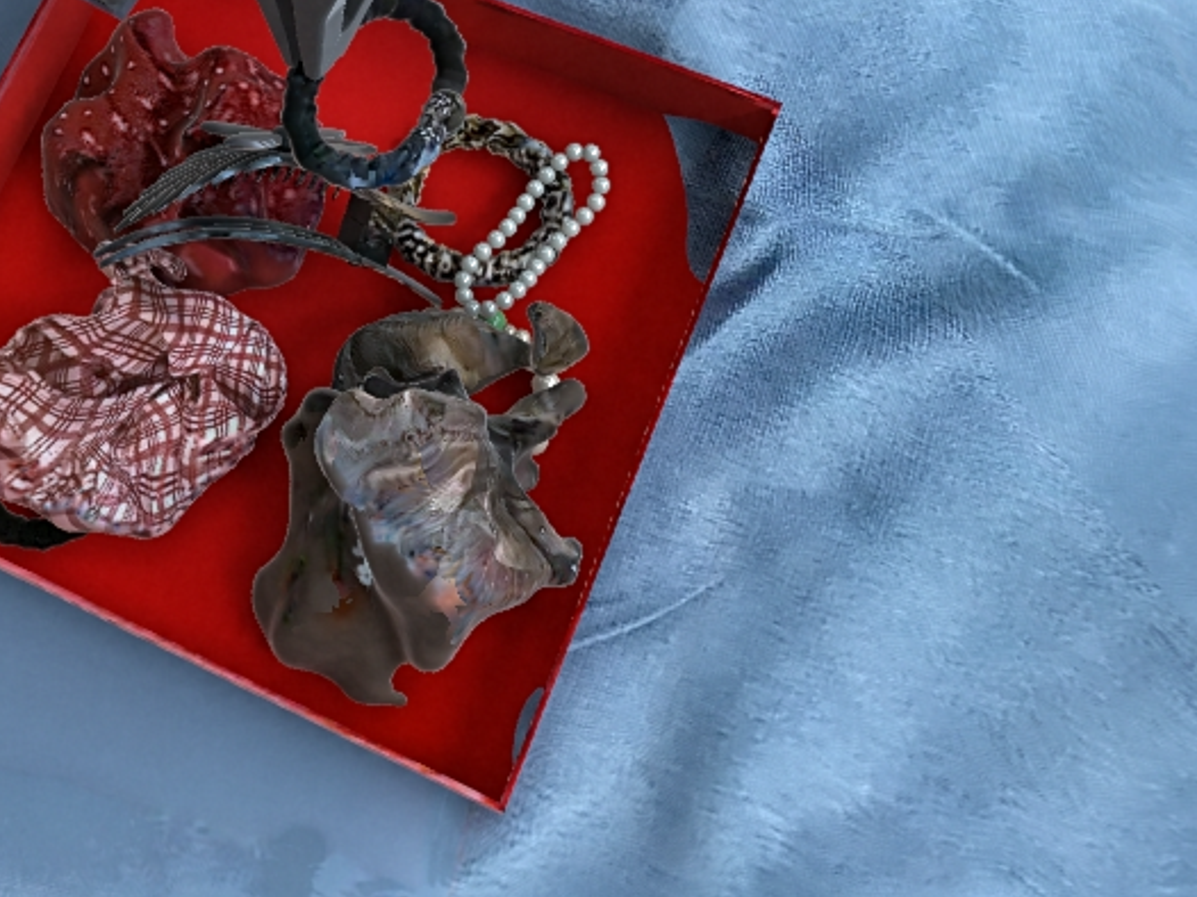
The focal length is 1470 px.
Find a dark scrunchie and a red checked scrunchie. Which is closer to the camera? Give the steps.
Dark scrunchie: pixel (376, 445), depth ≈ 39.2 cm
Red checked scrunchie: pixel (151, 408), depth ≈ 44.2 cm
Depths: 39.2 < 44.2
Closer: dark scrunchie
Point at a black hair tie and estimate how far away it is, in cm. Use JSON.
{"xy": [424, 151], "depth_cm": 38.6}
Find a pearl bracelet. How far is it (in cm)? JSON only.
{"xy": [504, 301], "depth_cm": 47.0}
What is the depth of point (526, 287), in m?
0.492
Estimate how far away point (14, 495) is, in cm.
44.7
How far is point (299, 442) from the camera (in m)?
0.423
